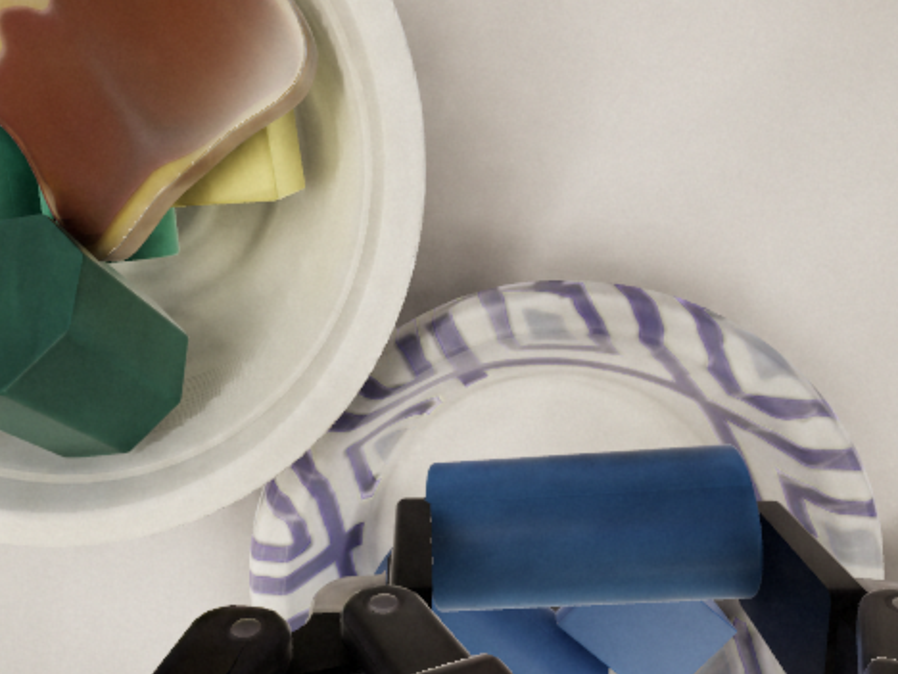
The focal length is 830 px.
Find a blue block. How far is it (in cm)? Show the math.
Position in the image: (651, 555)
Endpoints: (590, 453), (599, 604)
Span in pixels = √((599 − 590)² + (604 − 453)²) = 151 px
Physical span ≈ 2.8 cm
Depth = focal length × physical span / span in pixels = 830 × 2.8 / 151 = 15.4 cm
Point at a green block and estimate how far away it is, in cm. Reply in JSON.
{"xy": [31, 302], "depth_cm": 15.3}
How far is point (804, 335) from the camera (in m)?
0.219
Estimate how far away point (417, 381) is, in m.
0.188
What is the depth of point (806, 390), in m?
0.183
